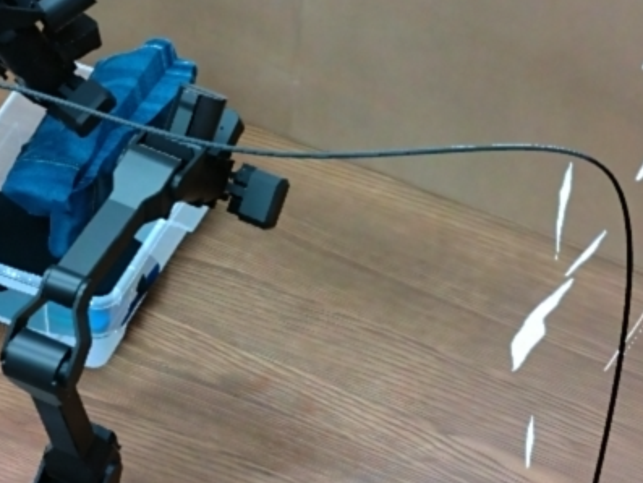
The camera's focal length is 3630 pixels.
Prompt: Give the depth of pixel (x=170, y=154) relative to the camera. A rough figure will do. Tell me briefly.
Response: Looks like 4.0 m.

Prompt: How much is the distance from pixel (x=352, y=200) to pixel (x=444, y=29)? A rough figure will do. Tell me briefly.
Response: They're about 0.3 m apart.

Prompt: What's the depth of pixel (x=444, y=29) in this frame? A rough figure will do. Tell me briefly.
Response: 4.5 m from the camera.

Prompt: What's the range from the camera to pixel (x=83, y=478)? A rough figure will do. Tell me briefly.
Response: About 4.1 m.

